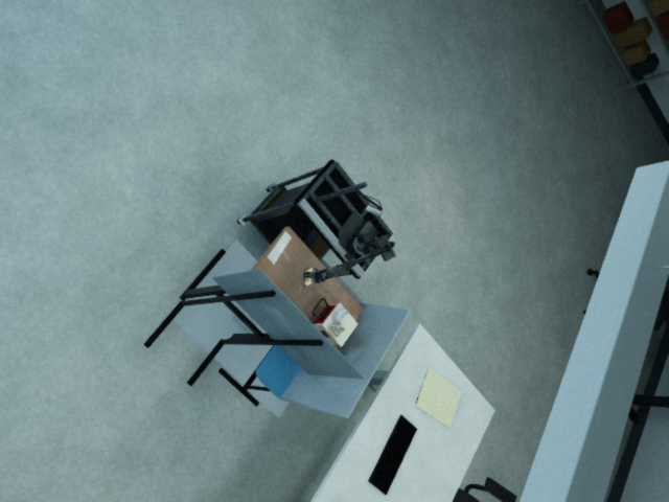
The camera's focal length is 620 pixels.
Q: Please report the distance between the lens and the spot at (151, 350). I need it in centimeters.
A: About 311 cm
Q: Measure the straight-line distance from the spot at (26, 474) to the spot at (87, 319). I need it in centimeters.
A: About 71 cm
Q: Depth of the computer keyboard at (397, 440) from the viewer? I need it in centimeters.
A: About 303 cm
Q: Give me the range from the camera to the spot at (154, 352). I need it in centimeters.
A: About 311 cm
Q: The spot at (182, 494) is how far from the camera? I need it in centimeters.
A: About 312 cm
